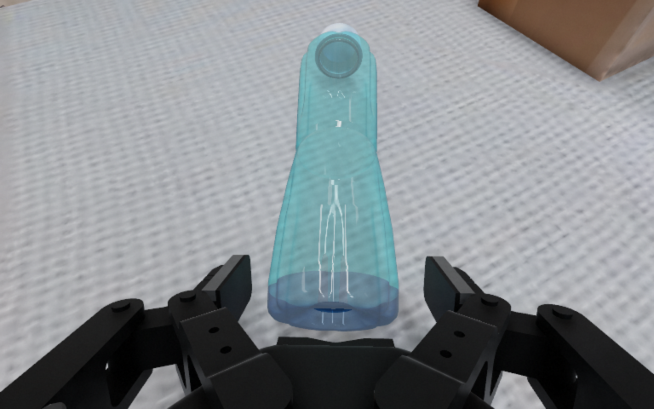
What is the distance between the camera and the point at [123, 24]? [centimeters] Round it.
35 cm

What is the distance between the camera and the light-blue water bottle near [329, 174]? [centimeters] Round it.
16 cm

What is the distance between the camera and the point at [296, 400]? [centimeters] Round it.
6 cm

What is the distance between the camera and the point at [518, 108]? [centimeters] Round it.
27 cm

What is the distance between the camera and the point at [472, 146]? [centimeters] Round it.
25 cm

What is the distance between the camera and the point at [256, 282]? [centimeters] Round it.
19 cm

